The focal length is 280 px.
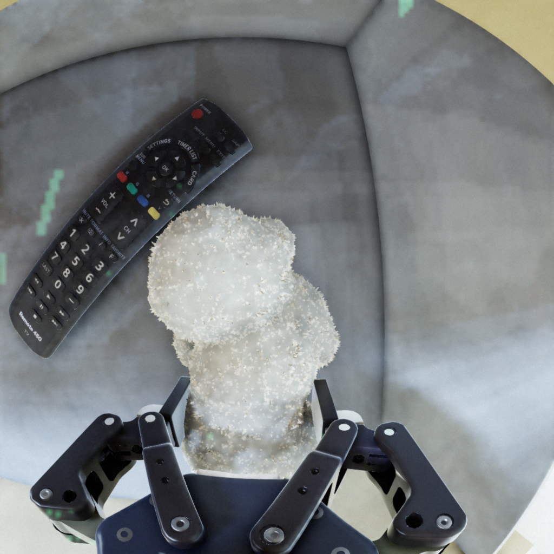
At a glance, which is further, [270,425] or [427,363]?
[427,363]

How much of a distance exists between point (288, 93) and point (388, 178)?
0.10 meters

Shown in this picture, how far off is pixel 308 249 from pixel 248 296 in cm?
9.9

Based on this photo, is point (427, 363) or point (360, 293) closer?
point (427, 363)

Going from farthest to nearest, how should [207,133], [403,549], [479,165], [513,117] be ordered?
1. [207,133]
2. [479,165]
3. [513,117]
4. [403,549]

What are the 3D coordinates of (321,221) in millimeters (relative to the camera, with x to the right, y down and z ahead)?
(33, -41, 199)

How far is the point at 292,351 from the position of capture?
117 mm

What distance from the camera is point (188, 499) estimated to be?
0.06 meters

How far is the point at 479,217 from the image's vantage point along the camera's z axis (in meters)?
0.11

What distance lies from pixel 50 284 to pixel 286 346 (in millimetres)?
156

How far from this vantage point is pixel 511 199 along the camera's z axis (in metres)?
0.09

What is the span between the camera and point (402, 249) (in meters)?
0.18

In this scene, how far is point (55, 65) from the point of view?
0.13 meters

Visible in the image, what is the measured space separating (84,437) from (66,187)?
170 millimetres

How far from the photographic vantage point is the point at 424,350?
16.8 centimetres

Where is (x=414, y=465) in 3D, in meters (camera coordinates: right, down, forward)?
(0.048, 0.066, 0.073)

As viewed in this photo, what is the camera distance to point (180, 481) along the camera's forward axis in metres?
0.07

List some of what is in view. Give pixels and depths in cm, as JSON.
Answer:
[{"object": "black remote control", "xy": [66, 283], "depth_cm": 14.2}]
